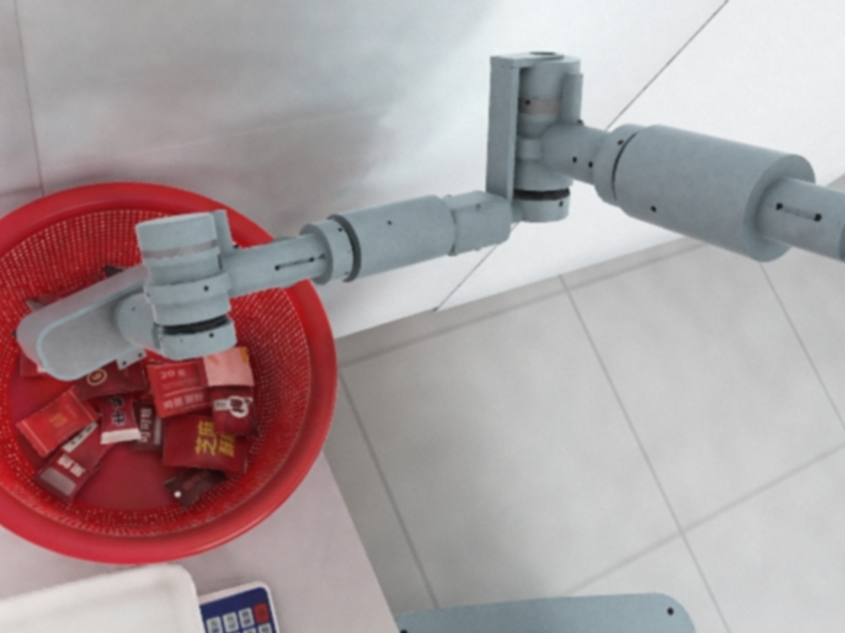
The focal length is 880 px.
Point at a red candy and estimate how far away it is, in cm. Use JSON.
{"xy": [115, 409], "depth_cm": 84.1}
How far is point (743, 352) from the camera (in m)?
2.173
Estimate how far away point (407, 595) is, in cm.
167.0
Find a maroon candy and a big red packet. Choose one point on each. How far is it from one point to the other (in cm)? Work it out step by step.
Maroon candy: at (61, 482), depth: about 80.4 cm
Big red packet: at (210, 450), depth: about 85.0 cm
Difference across the image: about 12.7 cm
Depth difference = 85.0 - 80.4 = 4.6 cm
Total distance = sqrt(difference across the image^2 + depth difference^2) = sqrt(12.7^2 + 4.6^2) = 13.5 cm
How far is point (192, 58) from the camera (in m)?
0.695
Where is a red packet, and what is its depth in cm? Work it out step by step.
Position in the image: (179, 387)
Opposite edges: (151, 392), (200, 381)
Size in pixels = sqrt((200 - 151)^2 + (392 - 381)^2) = 50 px
True size: about 4.8 cm
Depth = focal length * true size / size in pixels = 880 * 4.8 / 50 = 84.5 cm
